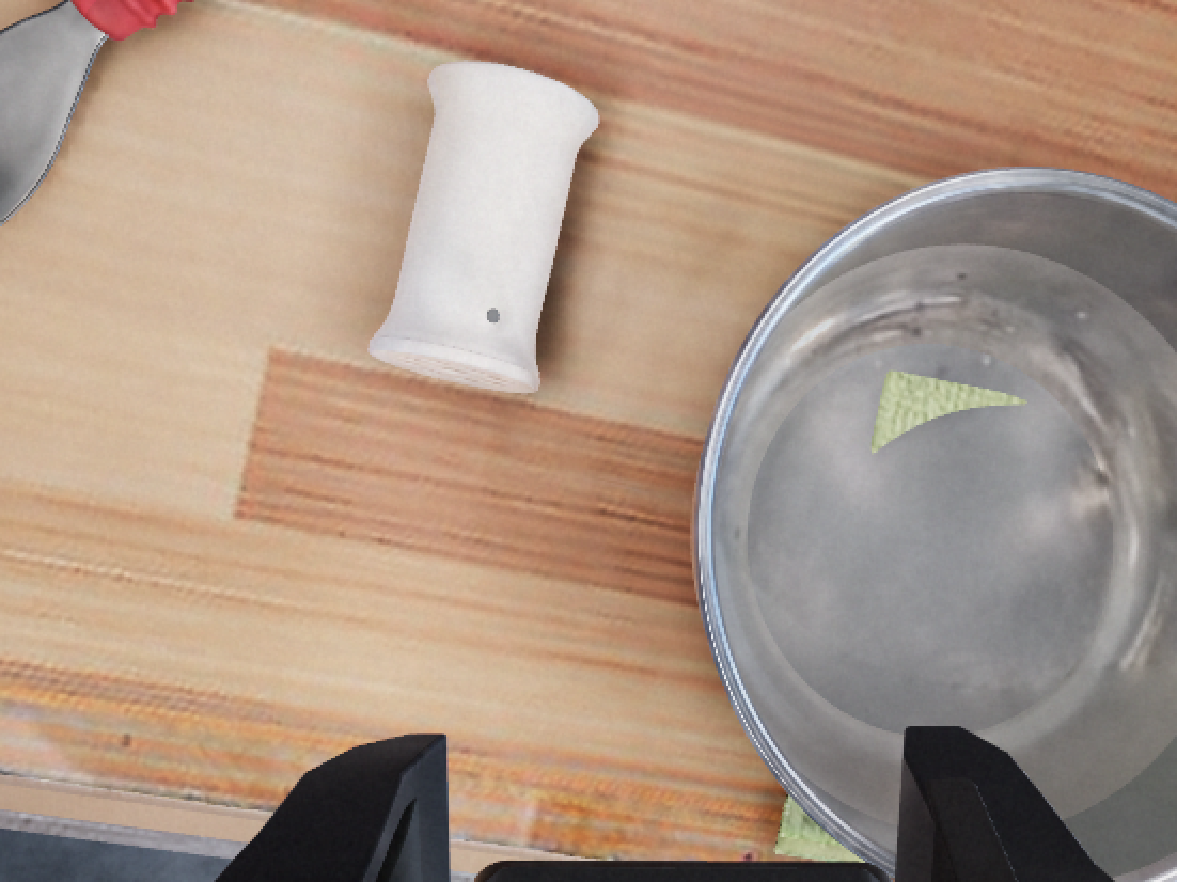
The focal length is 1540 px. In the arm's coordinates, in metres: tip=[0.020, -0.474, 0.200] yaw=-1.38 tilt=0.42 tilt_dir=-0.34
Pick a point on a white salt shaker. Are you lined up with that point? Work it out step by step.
White salt shaker: pixel (490, 195)
Spot straight below the gripper: (526, 720)
Offset right in the image: about -0.010 m
Offset up in the image: about 0.091 m
Image right, in the arm's axes = (cos(yaw), sin(yaw)) = (cos(-1.38), sin(-1.38)) = (0.190, -0.982)
Image up, in the arm's axes = (-sin(yaw), cos(yaw)) = (0.982, 0.190)
Move = offset right * image right + offset up * image up = -0.010 * (0.190, -0.982) + 0.091 * (0.982, 0.190) = (0.087, 0.027) m
New position = tip + move = (0.020, -0.474) + (0.087, 0.027) = (0.107, -0.447) m
Length of the move = sqrt(0.087^2 + 0.027^2) = 0.091 m
Lined up (within 0.02 m)? 0.091 >= 0.02, so no
